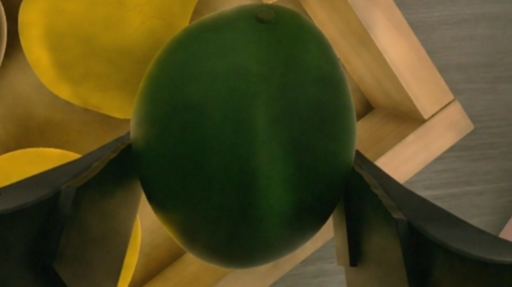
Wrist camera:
1. Estimate the straight-line distance from the gripper tips to the yellow fruit at (81,55). Answer in centimetres.
About 6.4 cm
